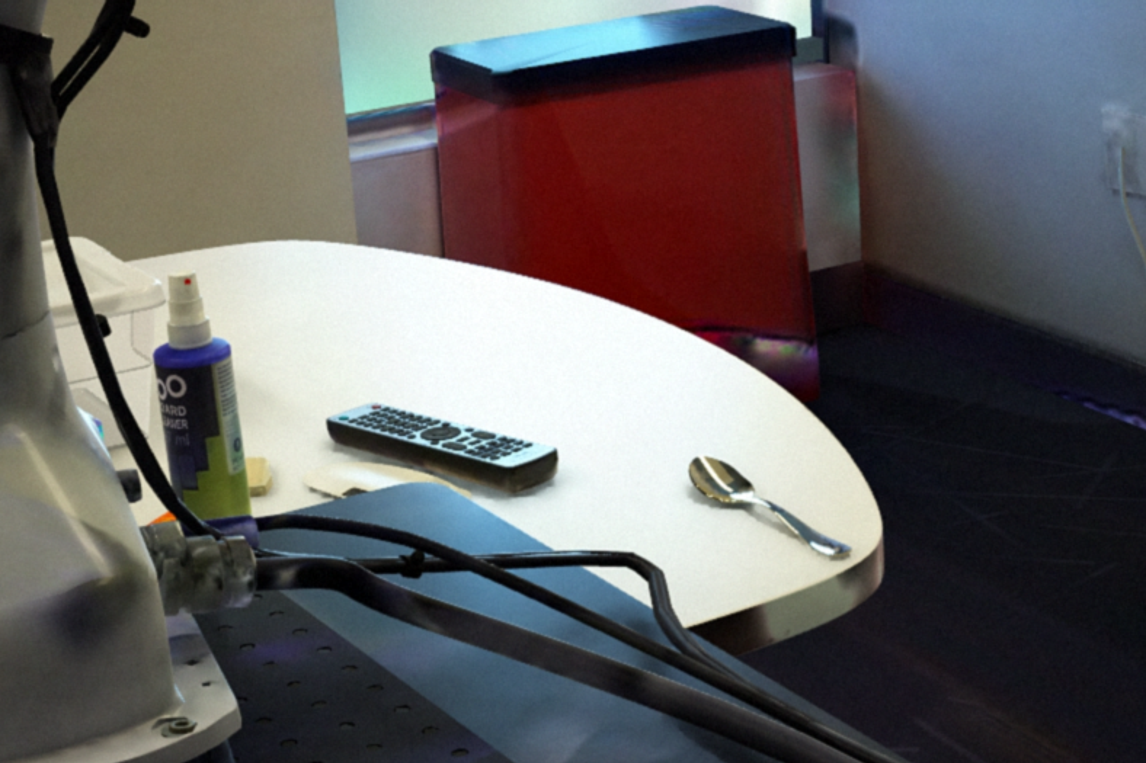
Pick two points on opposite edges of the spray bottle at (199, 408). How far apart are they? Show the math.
Real size ≈ 5.0 cm
Edges: (161, 413), (238, 403)
Size in the image = sqrt((238 - 161)^2 + (413 - 403)^2) = 78 px
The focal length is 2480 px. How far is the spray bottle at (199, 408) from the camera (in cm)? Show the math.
Depth = focal length * real size / size in the image = 2480 * 5.0 / 78 = 159.0 cm
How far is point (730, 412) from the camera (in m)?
1.83
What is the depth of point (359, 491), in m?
1.73
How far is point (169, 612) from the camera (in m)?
0.96
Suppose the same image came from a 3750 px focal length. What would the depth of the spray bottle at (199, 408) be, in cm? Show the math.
Depth = focal length * real size / size in the image = 3750 * 5.0 / 78 = 240.4 cm
